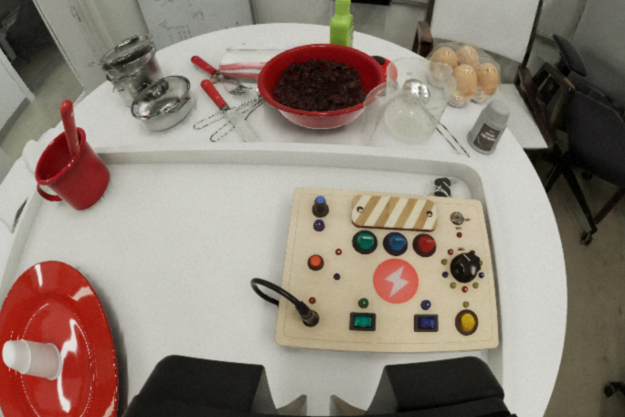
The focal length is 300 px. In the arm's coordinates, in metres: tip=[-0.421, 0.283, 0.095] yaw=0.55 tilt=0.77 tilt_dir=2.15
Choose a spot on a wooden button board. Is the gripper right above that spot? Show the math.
Wooden button board: at (375, 292)
Spot straight below the gripper: (321, 386)
Gap right in the image: about 0.045 m
Gap up in the image: about 0.079 m
Image right, in the arm's axes = (cos(yaw), sin(yaw)) = (cos(0.55), sin(0.55)) = (0.853, 0.523)
Image up, in the arm's axes = (-sin(yaw), cos(yaw)) = (-0.523, 0.853)
Move = gap right * image right + gap up * image up = 0.045 * (0.853, 0.523) + 0.079 * (-0.523, 0.853) = (-0.003, 0.091) m
Goal = tip + move = (-0.421, 0.283) + (-0.003, 0.091) = (-0.424, 0.374) m
Length of the move = sqrt((-0.003)^2 + 0.091^2) = 0.091 m
Lined up (within 0.02 m)? 0.091 >= 0.02, so no
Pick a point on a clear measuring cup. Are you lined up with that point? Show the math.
Clear measuring cup: at (408, 107)
Spot straight below the gripper: (321, 386)
Gap right in the image: about 0.096 m
Gap up in the image: about 0.270 m
Image right, in the arm's axes = (cos(yaw), sin(yaw)) = (cos(0.55), sin(0.55)) = (0.853, 0.523)
Image up, in the arm's axes = (-sin(yaw), cos(yaw)) = (-0.523, 0.853)
Move = gap right * image right + gap up * image up = 0.096 * (0.853, 0.523) + 0.270 * (-0.523, 0.853) = (-0.059, 0.281) m
Goal = tip + move = (-0.421, 0.283) + (-0.059, 0.281) = (-0.480, 0.564) m
Length of the move = sqrt((-0.059)^2 + 0.281^2) = 0.287 m
Lined up (within 0.02 m)? 0.287 >= 0.02, so no
